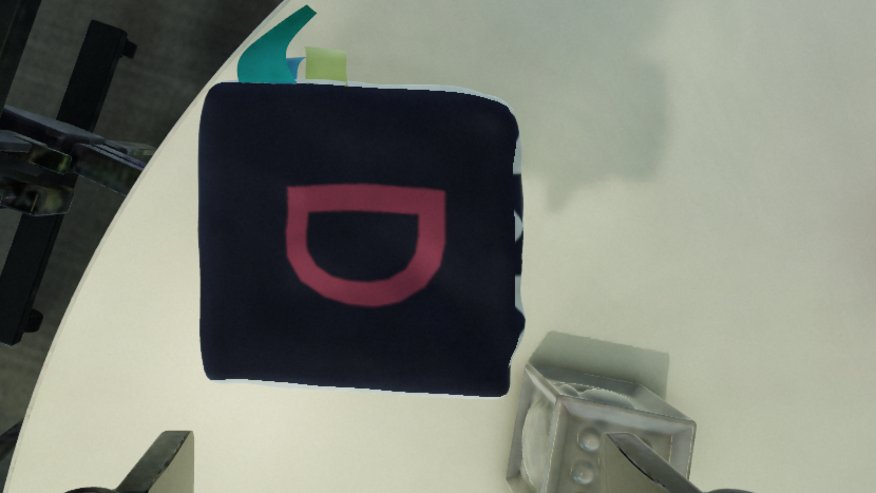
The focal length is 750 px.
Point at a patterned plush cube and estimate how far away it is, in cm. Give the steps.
Location: (291, 191)
Edge pixels: (198, 201), (523, 201)
Apparent span = 523 - 198 = 325 px
Real span: about 8.1 cm
Distance from the camera = focal length * real span / apparent span = 750 * 8.1 / 325 = 18.7 cm
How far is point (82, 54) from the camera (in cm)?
129.1
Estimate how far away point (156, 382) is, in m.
0.34
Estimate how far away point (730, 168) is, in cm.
35.0
